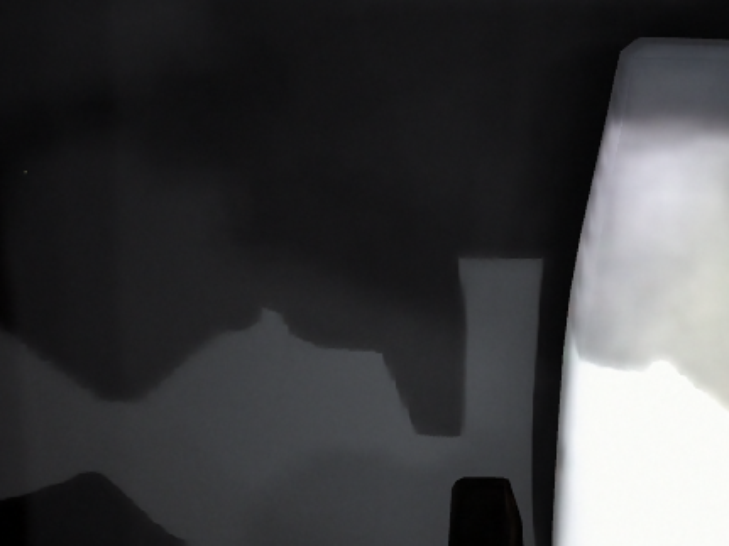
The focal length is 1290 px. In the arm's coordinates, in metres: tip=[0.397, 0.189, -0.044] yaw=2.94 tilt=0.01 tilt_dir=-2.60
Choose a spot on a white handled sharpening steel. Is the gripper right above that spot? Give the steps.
White handled sharpening steel: at (679, 137)
Where the gripper would land: (695, 524)
Error right in the image ≈ -0.006 m
Error up in the image ≈ 0.052 m
Image right, in the arm's axes = (cos(yaw), sin(yaw)) = (cos(2.94), sin(2.94)) = (-0.980, 0.200)
Image up, in the arm's axes = (-sin(yaw), cos(yaw)) = (-0.200, -0.980)
Move = error right · image right + error up · image up = -0.006 · (-0.980, 0.200) + 0.052 · (-0.200, -0.980) = (-0.005, -0.052) m
Goal = tip + move = (0.397, 0.189) + (-0.005, -0.052) = (0.392, 0.137) m
Distance to move = √((-0.005)² + (-0.052)²) = 0.052 m
Lined up (within 0.02 m)? 0.052 ≥ 0.02, so no
